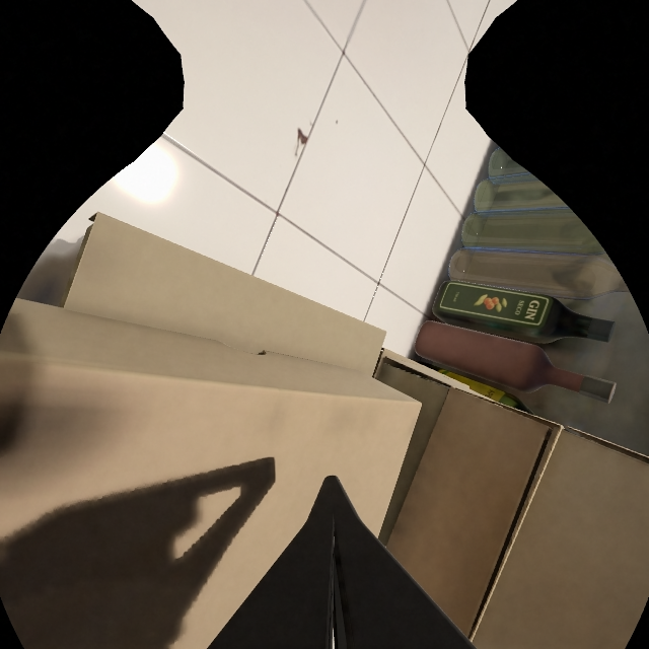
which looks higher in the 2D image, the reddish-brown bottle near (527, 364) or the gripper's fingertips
The reddish-brown bottle near (527, 364)

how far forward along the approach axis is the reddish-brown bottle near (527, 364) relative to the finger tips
314 mm

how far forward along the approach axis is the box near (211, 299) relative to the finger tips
76 mm

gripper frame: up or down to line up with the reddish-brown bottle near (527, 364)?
Down

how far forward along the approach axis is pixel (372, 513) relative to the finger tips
68 mm

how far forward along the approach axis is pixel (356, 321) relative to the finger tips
147 mm

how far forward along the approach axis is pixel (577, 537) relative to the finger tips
35 mm

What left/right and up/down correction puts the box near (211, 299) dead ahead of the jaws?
Left 67 mm / up 59 mm

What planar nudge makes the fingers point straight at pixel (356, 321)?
Right 23 mm / up 27 mm

